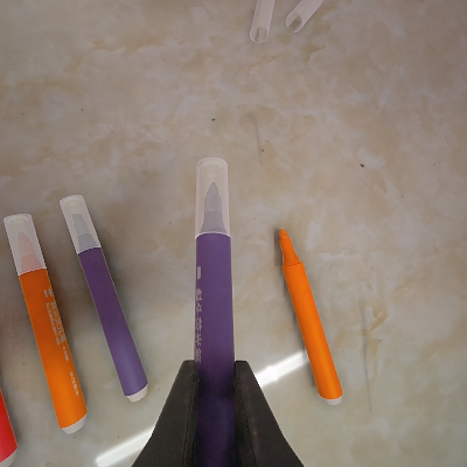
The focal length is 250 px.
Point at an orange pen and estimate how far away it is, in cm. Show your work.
Pixel: (309, 312)
Opposite edges: (280, 228), (334, 404)
Size in pixels = √((334 - 280)² + (404 - 228)²) = 184 px
Physical size ≈ 12.4 cm
Depth = focal length × physical size / size in pixels = 250 × 12.4 / 184 = 16.8 cm
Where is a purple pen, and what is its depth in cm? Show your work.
Pixel: (97, 281)
Opposite edges: (89, 248), (139, 399)
Size in pixels = √((139 - 89)² + (399 - 248)²) = 159 px
Physical size ≈ 9.7 cm
Depth = focal length × physical size / size in pixels = 250 × 9.7 / 159 = 15.3 cm
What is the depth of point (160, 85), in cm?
19.7
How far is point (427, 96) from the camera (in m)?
0.23
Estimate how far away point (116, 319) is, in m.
0.16
